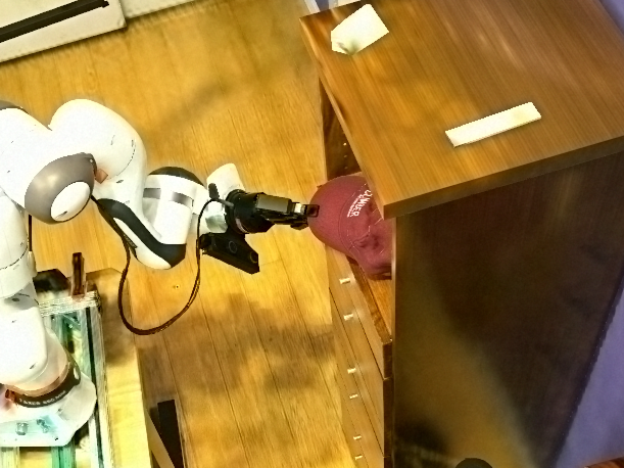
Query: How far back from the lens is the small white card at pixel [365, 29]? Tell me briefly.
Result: Close to 139 cm.
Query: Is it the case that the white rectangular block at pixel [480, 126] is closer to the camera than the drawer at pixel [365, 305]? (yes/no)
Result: yes
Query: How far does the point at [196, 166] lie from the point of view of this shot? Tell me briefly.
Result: I'd estimate 323 cm.
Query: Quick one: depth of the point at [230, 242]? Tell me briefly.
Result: I'd estimate 171 cm.
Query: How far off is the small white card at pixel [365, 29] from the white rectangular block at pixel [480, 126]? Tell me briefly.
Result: roughly 23 cm
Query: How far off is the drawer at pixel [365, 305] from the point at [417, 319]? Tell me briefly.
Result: roughly 13 cm
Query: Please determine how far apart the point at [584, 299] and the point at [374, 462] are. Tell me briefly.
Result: They're about 73 cm apart.
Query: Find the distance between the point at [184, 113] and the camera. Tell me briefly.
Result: Around 337 cm.
